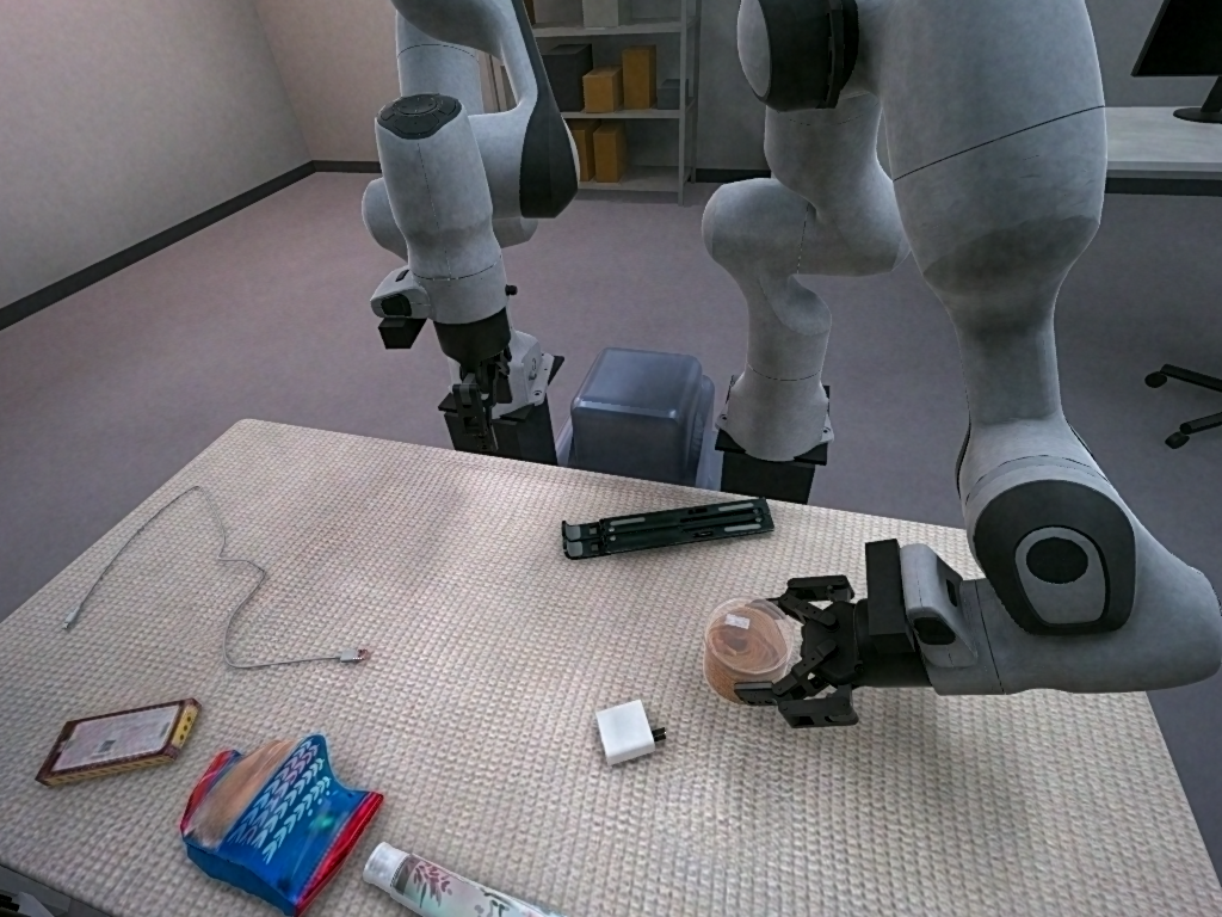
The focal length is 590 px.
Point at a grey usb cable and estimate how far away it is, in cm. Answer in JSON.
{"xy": [72, 616], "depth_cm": 76.5}
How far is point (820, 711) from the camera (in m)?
0.48
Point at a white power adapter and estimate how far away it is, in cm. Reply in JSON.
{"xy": [629, 732], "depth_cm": 59.2}
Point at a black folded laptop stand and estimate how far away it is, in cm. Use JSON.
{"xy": [723, 525], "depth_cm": 80.4}
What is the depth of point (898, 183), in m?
0.38
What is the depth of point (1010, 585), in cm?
39.9
